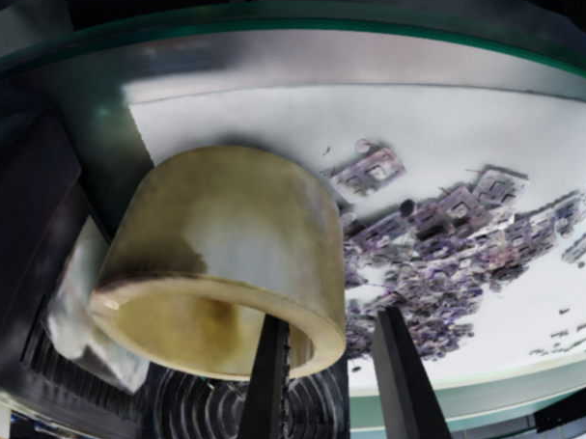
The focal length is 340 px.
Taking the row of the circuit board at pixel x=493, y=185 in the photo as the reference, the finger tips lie below it.
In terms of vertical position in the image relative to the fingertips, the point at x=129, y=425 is further down.
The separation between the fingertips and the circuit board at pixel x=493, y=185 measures 3.3 inches.
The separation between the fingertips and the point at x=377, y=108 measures 3.0 inches.
